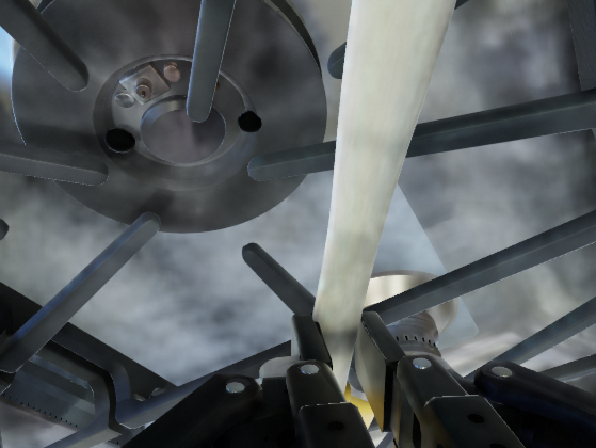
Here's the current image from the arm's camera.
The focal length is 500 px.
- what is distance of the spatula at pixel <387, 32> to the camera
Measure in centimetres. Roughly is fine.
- 9 centimetres.
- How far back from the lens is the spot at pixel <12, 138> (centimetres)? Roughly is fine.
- 23 centimetres.
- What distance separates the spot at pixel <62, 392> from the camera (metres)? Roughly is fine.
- 0.34 metres.
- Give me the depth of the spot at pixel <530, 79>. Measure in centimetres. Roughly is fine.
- 18 centimetres.
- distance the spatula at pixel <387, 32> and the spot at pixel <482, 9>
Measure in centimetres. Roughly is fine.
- 10 centimetres.
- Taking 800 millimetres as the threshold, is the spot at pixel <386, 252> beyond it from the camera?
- No.
